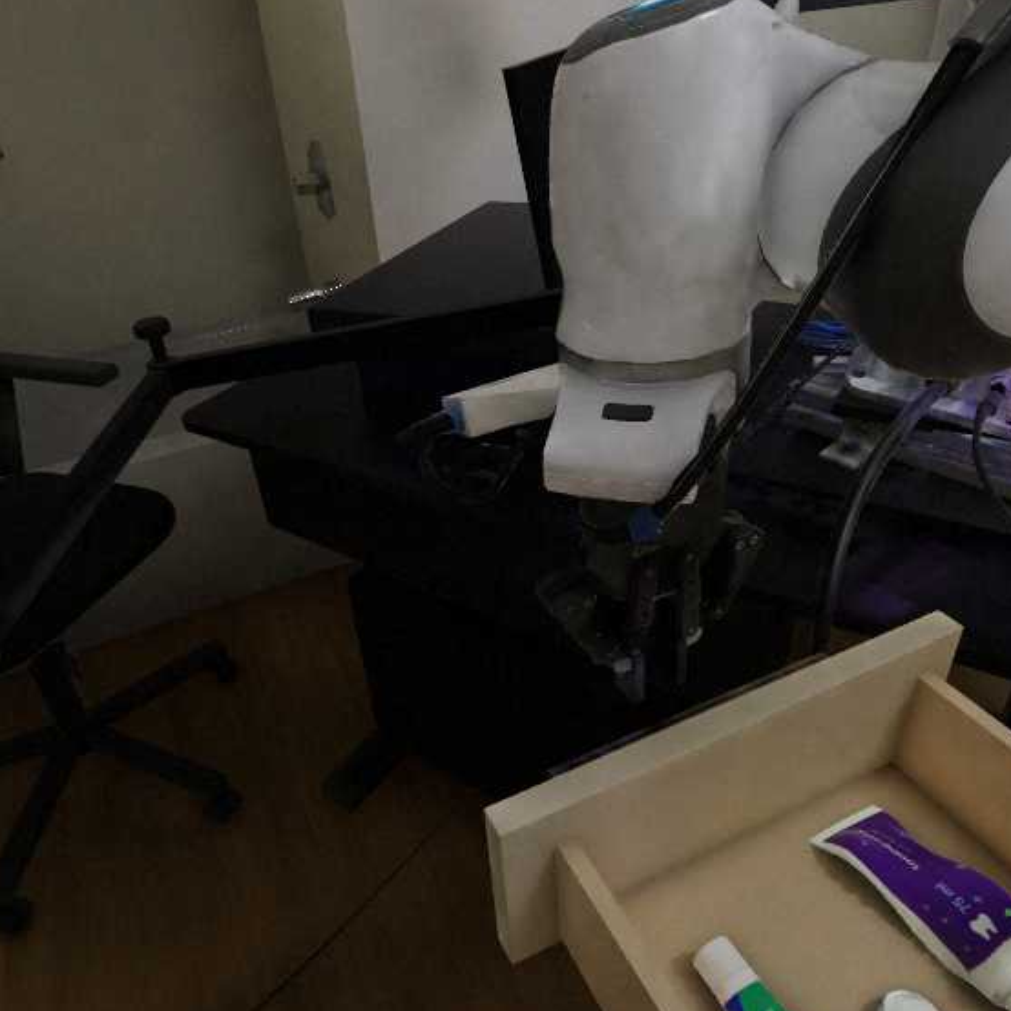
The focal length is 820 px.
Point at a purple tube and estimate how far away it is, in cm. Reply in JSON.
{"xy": [1008, 948], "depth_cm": 38.9}
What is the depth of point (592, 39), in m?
0.31
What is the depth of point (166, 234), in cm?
204.9
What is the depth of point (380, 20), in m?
1.39
